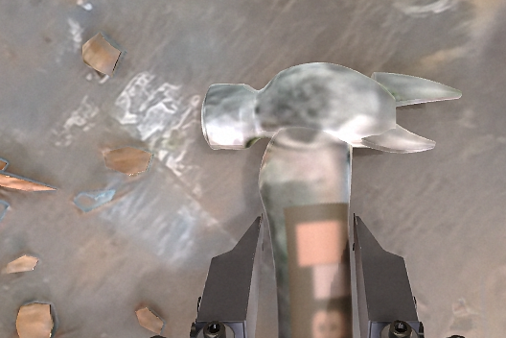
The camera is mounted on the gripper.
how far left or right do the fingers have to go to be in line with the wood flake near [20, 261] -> 12.0 cm to the left
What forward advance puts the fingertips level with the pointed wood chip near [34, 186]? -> Approx. 3.0 cm
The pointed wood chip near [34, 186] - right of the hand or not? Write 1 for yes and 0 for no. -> 0
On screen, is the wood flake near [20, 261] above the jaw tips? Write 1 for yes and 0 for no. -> 0
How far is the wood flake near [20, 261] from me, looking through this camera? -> Approx. 21.3 cm
